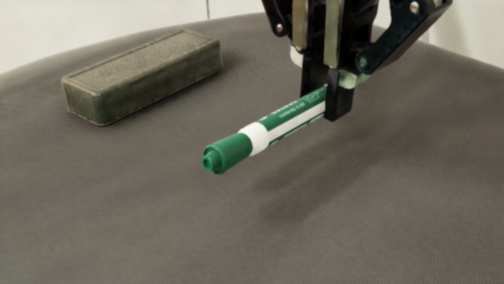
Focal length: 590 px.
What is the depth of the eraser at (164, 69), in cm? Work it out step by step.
Real size ≈ 13.4 cm
Edge pixels: (67, 109), (221, 46)
Size in the image = √((221 − 67)² + (109 − 46)²) = 166 px
Distance from the camera = focal length × real size ÷ size in the image = 590 × 13.4 ÷ 166 = 47.6 cm
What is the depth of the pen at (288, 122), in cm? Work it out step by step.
Real size ≈ 1.6 cm
Edge pixels: (281, 108), (293, 131)
Size in the image = √((293 − 281)² + (131 − 108)²) = 26 px
Distance from the camera = focal length × real size ÷ size in the image = 590 × 1.6 ÷ 26 = 36.3 cm
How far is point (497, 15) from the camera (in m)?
0.63
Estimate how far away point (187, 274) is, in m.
0.30
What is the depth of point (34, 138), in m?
0.43
